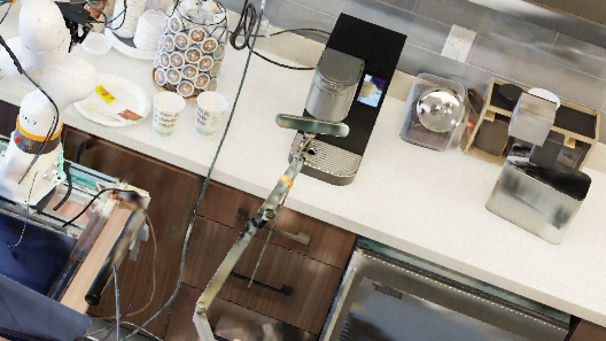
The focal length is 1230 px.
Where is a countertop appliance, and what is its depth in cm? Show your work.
Location: (534, 183)
Endpoints: (507, 155), (589, 186)
Size in pixels = √((589 − 507)² + (186 − 155)²) = 88 px
True size ≈ 23.4 cm
Depth = focal length × true size / size in pixels = 1230 × 23.4 / 88 = 327.1 cm
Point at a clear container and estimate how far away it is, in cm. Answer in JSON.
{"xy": [406, 134], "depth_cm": 362.0}
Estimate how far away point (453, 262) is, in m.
3.306
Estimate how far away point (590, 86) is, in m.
3.559
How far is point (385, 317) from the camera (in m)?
3.437
